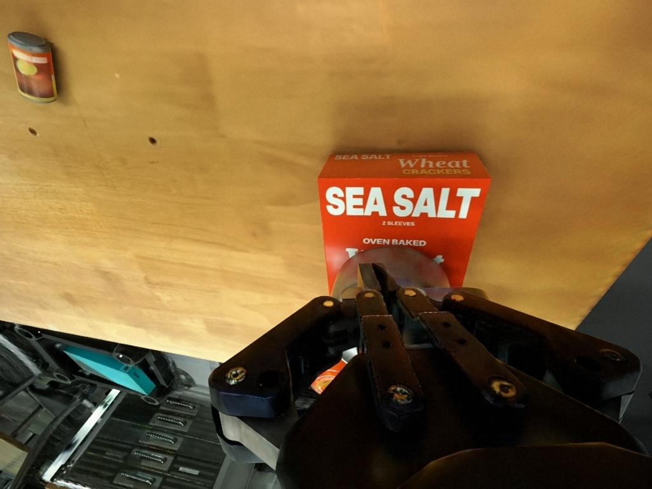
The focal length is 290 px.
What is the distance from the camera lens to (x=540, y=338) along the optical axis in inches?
3.77

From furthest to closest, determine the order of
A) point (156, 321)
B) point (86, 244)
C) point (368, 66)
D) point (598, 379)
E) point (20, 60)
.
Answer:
point (156, 321) > point (86, 244) > point (20, 60) > point (368, 66) > point (598, 379)

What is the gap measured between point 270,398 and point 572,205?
1.070ft

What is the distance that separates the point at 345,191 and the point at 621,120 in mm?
224

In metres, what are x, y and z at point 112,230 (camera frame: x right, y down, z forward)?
(-0.308, -0.020, 0.415)

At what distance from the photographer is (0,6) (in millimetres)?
266

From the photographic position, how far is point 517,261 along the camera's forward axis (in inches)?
12.53

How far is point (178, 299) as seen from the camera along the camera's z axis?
0.483 meters

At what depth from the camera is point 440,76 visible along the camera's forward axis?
0.764 ft

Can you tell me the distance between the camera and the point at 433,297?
0.208 m

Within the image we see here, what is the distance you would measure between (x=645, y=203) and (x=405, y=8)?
0.890ft

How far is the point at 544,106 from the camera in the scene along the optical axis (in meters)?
0.232

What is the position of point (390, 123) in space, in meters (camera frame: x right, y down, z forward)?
(0.059, -0.109, 0.261)

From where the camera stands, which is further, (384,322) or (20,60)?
(20,60)

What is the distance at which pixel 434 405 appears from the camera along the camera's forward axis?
7.4cm

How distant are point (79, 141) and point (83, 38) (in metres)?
0.117

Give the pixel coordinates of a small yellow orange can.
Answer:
(37, 87)

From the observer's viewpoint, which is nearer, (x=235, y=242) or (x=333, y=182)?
(x=333, y=182)
